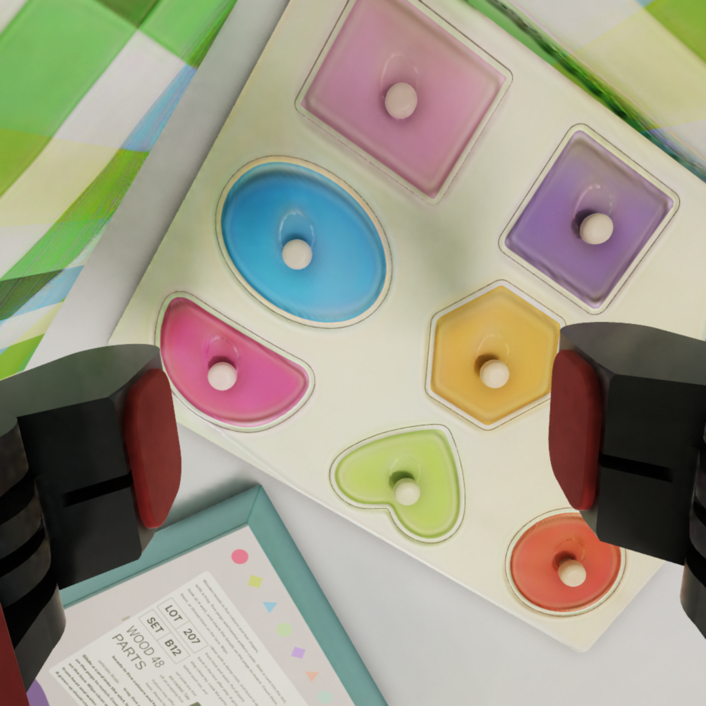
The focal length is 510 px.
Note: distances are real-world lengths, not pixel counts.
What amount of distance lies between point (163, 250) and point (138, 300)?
0.087 feet

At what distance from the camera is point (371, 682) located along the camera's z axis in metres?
0.29

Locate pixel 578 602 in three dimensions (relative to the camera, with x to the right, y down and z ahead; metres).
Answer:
(0.120, 0.132, 0.269)

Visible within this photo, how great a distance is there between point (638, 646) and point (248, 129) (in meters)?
0.34

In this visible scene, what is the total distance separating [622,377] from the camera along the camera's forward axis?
98 millimetres

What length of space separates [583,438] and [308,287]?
5.87 inches

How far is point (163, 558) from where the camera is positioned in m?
0.23

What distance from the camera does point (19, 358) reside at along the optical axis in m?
0.43

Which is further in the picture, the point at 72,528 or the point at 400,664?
the point at 400,664

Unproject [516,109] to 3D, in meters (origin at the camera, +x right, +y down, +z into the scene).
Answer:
(0.069, -0.102, 0.212)

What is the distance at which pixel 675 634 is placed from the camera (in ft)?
0.93

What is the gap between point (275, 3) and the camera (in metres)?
0.21

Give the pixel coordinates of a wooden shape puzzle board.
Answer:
[522,129]

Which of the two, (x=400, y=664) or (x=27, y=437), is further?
(x=400, y=664)

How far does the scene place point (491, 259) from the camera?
0.745 ft

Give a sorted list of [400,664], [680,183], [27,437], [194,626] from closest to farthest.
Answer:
1. [27,437]
2. [680,183]
3. [194,626]
4. [400,664]

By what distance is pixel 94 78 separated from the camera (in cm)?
18.1

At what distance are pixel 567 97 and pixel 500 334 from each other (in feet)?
0.34
